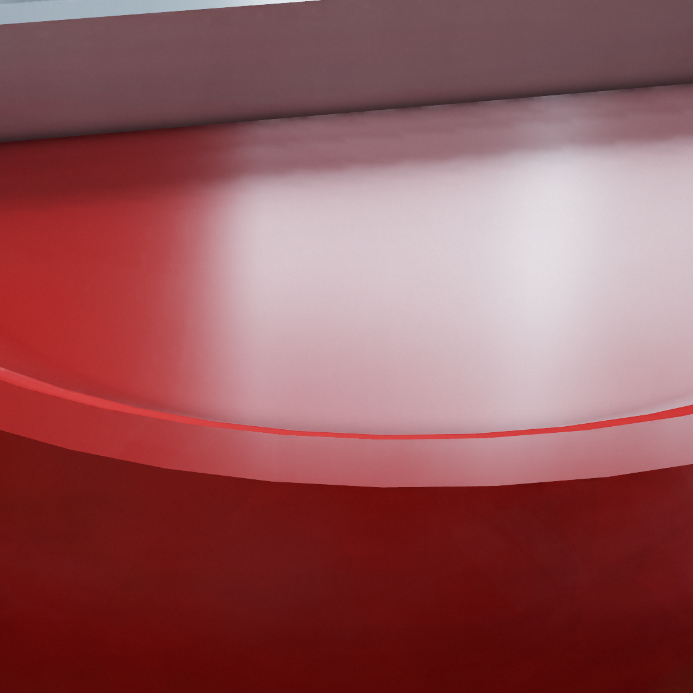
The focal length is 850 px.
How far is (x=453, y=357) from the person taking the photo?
0.133ft

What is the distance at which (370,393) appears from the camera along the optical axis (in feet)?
0.127

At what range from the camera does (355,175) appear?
5.4 centimetres

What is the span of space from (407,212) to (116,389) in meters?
0.021

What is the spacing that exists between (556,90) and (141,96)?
3.0 centimetres

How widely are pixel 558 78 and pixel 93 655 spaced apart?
0.166ft

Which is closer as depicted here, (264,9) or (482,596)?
(482,596)

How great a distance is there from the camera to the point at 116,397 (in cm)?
3.9

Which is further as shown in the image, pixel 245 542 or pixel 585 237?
pixel 585 237

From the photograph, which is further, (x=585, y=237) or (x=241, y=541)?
(x=585, y=237)

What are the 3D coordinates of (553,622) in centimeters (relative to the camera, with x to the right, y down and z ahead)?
(0.6, 0.9, 2.6)

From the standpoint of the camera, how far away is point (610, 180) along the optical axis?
0.053 meters

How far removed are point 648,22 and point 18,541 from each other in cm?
5.4

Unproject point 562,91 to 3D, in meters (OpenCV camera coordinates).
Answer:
(0.016, -0.019, 0.062)

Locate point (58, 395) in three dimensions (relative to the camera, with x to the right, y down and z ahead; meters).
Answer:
(-0.010, 0.002, 0.030)

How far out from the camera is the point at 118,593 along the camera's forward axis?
0.091ft

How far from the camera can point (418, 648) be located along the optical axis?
0.027 meters

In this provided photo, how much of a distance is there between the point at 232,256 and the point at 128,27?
0.064 ft

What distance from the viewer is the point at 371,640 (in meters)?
0.027

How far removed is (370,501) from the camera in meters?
0.026
